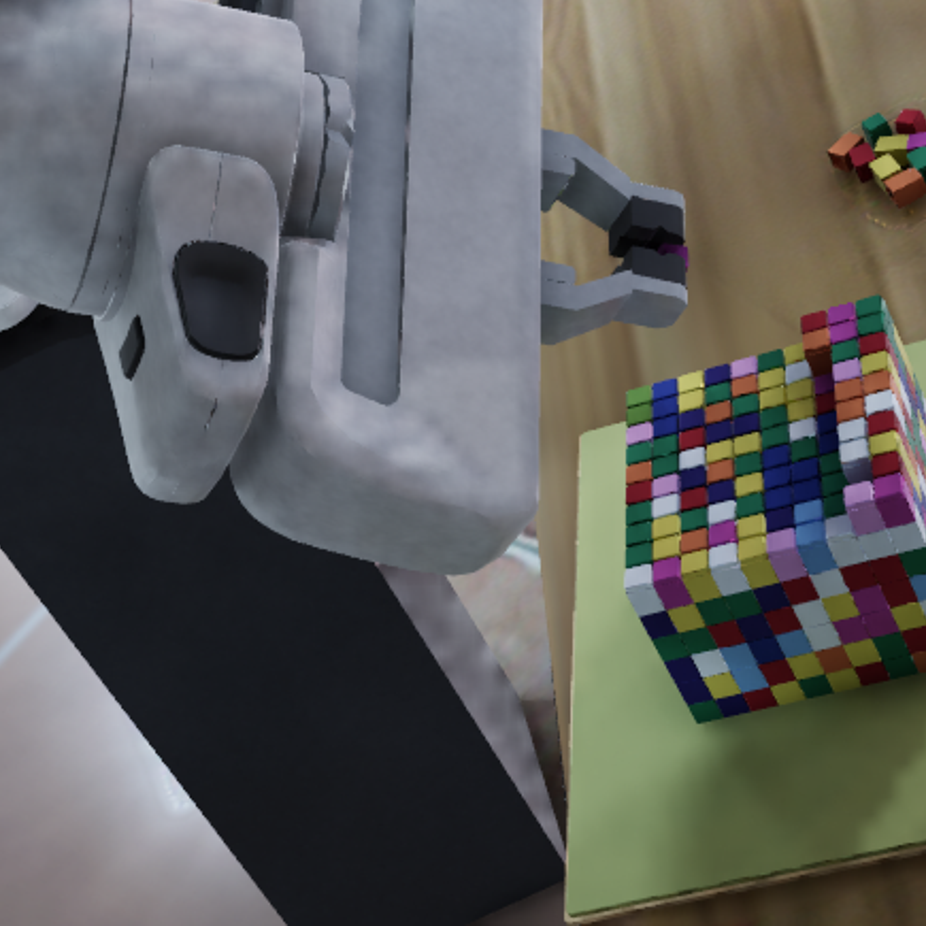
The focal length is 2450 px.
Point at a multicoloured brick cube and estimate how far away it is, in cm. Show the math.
Location: (750, 480)
Edge pixels: (749, 357), (826, 693)
Size in the image = √((826 − 749)² + (693 − 357)²) = 345 px
Physical size ≈ 9.8 cm
Distance = focal length × physical size ÷ size in the image = 2450 × 9.8 ÷ 345 = 69.6 cm
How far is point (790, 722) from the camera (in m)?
0.676
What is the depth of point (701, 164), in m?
0.894
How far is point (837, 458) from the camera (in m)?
0.660
